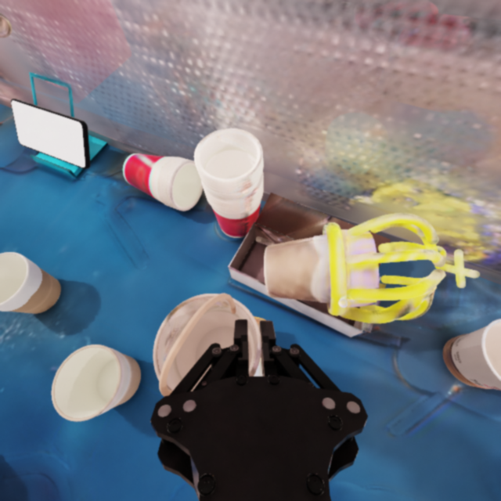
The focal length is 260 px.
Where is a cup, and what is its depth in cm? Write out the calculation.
Location: (325, 275)
Edge pixels: (265, 285), (463, 258)
Apparent size = sqrt((463 - 265)^2 + (285 - 258)^2) = 200 px
Physical size: about 18.9 cm
Depth = focal length * physical size / apparent size = 260 * 18.9 / 200 = 24.6 cm
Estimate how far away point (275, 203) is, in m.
0.347
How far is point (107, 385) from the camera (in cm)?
30.3
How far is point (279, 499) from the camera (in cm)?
8.3
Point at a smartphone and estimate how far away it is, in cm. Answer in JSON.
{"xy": [46, 137], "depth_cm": 43.1}
